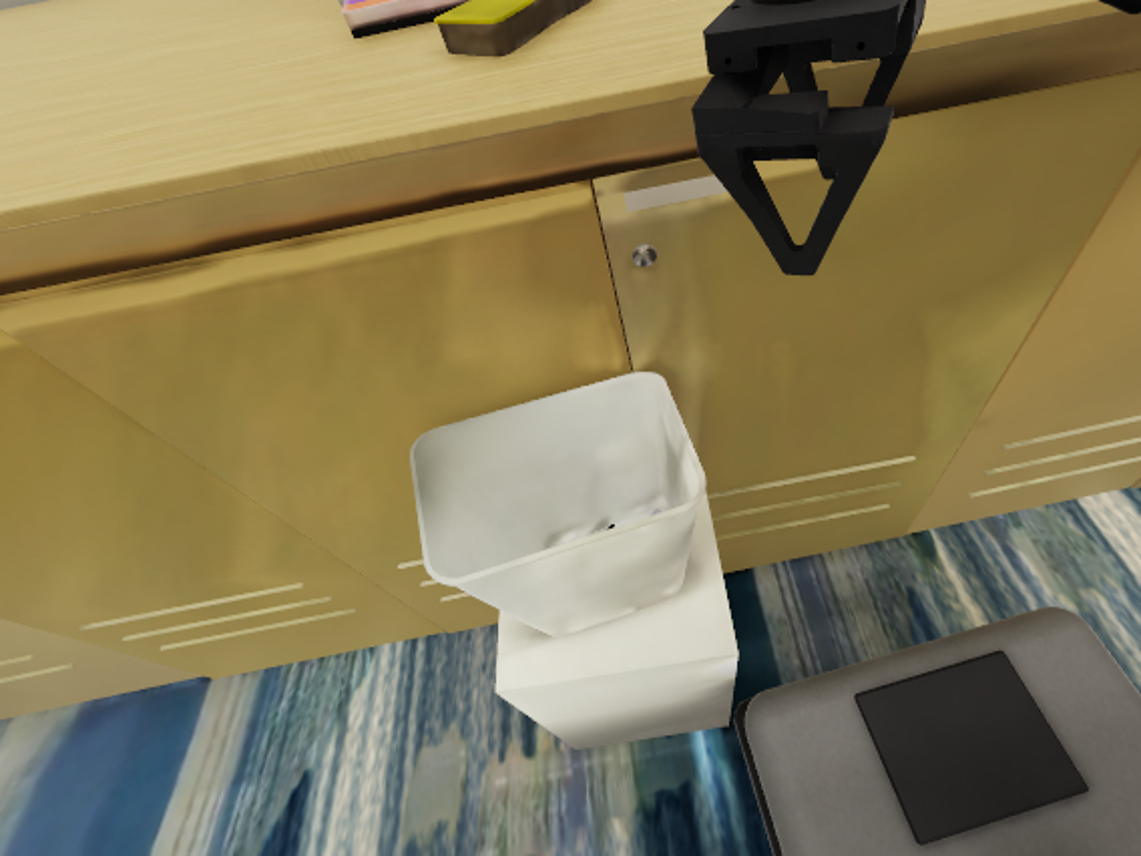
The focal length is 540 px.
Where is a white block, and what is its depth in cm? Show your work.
Pixel: (696, 668)
Edge pixels: (498, 653), (729, 607)
Apparent size = sqrt((729 - 498)^2 + (653 - 607)^2) = 236 px
Physical size ≈ 24.1 cm
Depth = focal length * physical size / apparent size = 540 * 24.1 / 236 = 55.1 cm
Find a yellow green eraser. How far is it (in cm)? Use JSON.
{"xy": [501, 19], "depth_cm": 35.8}
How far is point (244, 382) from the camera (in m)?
0.44
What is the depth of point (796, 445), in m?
0.66
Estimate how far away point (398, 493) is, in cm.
59.6
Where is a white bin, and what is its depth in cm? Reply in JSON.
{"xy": [521, 485], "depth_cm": 54.6}
